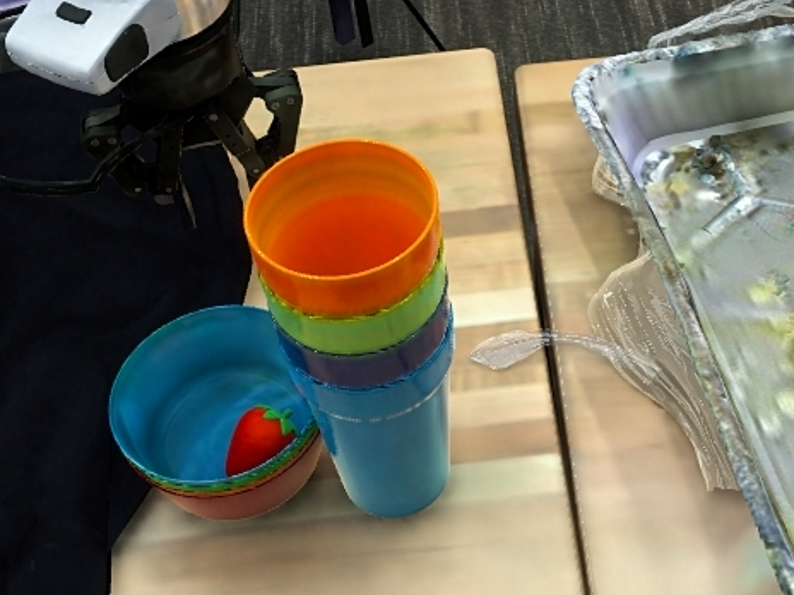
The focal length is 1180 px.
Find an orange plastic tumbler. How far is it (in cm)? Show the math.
Pixel: (375, 231)
Edge pixels: (255, 258), (437, 197)
Apparent span = √((437 − 255)² + (258 − 197)²) = 192 px
Physical span ≈ 8.9 cm
Depth = focal length × physical span ÷ apparent span = 1180 × 8.9 ÷ 192 = 54.7 cm
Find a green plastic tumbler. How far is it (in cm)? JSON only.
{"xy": [385, 330], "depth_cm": 53.7}
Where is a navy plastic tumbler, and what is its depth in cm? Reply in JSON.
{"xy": [389, 368], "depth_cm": 55.7}
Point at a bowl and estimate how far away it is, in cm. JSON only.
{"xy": [298, 471], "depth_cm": 67.0}
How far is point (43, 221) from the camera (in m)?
0.855
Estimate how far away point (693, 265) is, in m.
0.800
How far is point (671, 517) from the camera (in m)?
0.678
